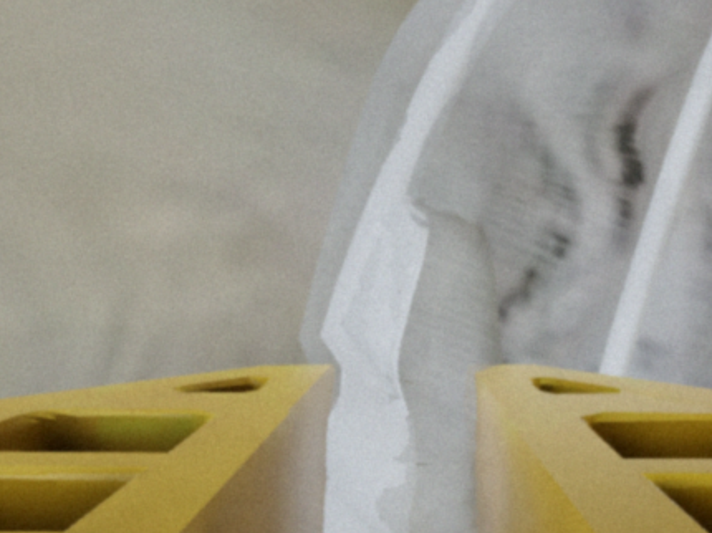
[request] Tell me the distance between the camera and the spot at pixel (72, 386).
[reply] Roughly 12.2 centimeters.
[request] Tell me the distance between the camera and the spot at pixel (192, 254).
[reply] Roughly 12.5 centimeters.
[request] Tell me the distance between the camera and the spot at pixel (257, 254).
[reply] Roughly 12.7 centimeters.
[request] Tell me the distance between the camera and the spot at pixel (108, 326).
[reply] Roughly 12.3 centimeters.
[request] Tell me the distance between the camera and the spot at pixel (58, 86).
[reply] Roughly 12.0 centimeters.
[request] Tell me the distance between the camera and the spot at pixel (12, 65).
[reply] Roughly 11.9 centimeters.
